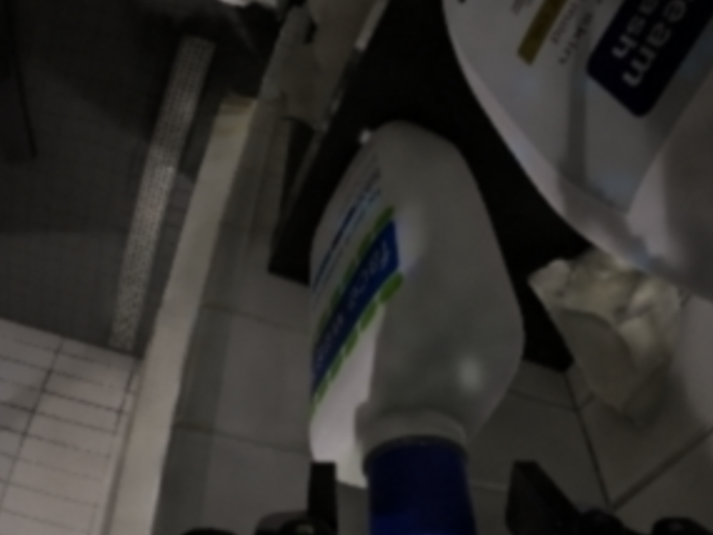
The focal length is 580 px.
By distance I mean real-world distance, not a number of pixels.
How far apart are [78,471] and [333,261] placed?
129.9 cm

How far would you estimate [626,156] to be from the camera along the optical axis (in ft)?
0.307

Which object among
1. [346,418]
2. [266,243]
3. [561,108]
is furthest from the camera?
[266,243]

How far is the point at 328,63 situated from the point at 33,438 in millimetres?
1319

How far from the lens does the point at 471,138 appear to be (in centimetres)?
26.7

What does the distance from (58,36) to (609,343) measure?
47.57 inches

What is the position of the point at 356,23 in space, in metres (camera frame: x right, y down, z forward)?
(0.000, -0.143, 0.319)

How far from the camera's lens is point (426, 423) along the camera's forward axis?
159 millimetres

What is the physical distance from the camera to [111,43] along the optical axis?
1083 mm

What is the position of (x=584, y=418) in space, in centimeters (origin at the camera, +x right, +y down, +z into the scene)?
(14.2, 8.9, 32.9)

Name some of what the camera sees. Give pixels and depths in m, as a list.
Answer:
- white lotion bottle (374, 333): 0.170 m

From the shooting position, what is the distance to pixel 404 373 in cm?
15.8

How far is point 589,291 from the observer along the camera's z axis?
30.1 cm

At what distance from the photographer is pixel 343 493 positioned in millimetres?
221

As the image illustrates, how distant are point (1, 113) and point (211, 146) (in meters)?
0.596

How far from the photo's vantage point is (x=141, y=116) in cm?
118.3

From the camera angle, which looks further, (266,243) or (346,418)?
(266,243)
